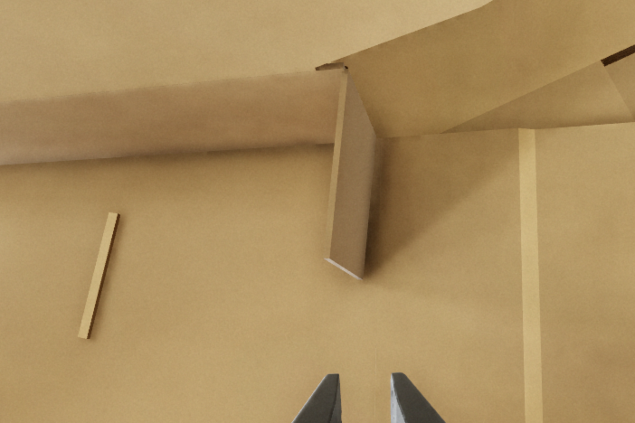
The left/right gap between the gripper fingers and the brown cardboard strip seen at 87,318 measures 0.11 m left.
Measured from the fingertips, the spot at pixel 369,337 is 0.05 m away.
The brown cardboard strip seen at 87,318 sits 0.19 m from the camera.
